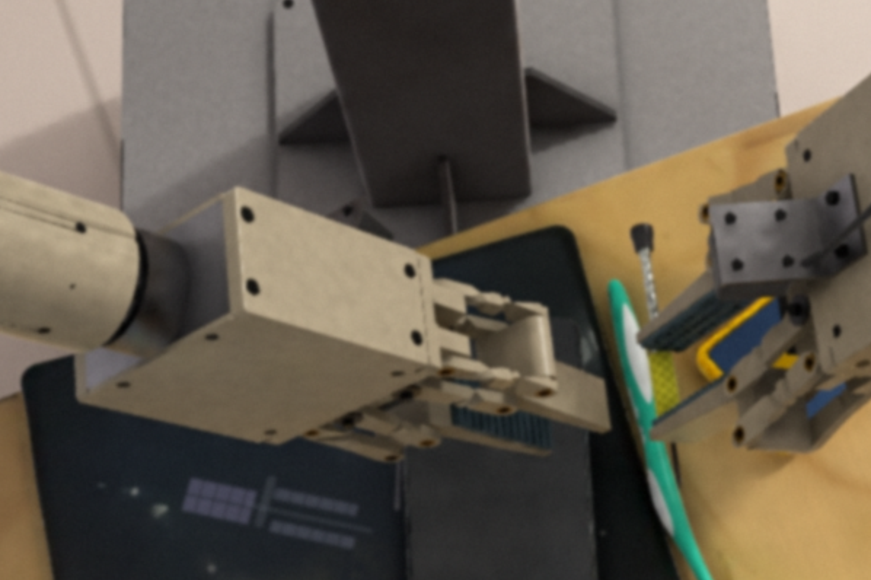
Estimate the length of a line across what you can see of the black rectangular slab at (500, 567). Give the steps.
Actual size ≈ 7.6 cm
Edges: (410, 572), (591, 562)
Apparent size = √((591 − 410)² + (572 − 562)²) = 181 px
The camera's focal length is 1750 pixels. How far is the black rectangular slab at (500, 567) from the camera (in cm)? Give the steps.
Depth = focal length × actual size / apparent size = 1750 × 7.6 / 181 = 73.5 cm
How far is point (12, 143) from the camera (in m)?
1.663
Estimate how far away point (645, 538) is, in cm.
74.9
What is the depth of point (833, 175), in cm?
55.0
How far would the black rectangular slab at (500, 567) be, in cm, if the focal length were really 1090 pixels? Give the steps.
Depth = focal length × actual size / apparent size = 1090 × 7.6 / 181 = 45.8 cm
